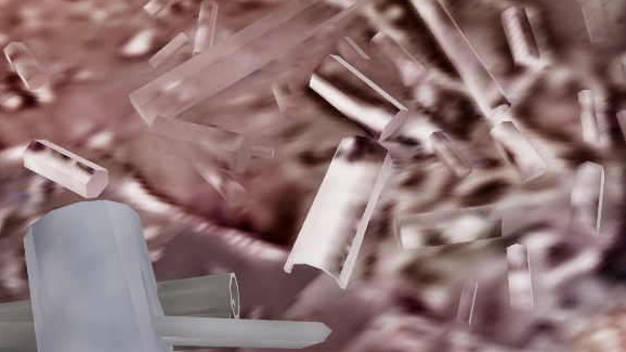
Q: Range to the scrap pipe at (x=329, y=217)?
A: 0.220 m
Q: How wide do my fingers need to spread to hold the scrap pipe at (x=329, y=217)?
A: 0.022 m
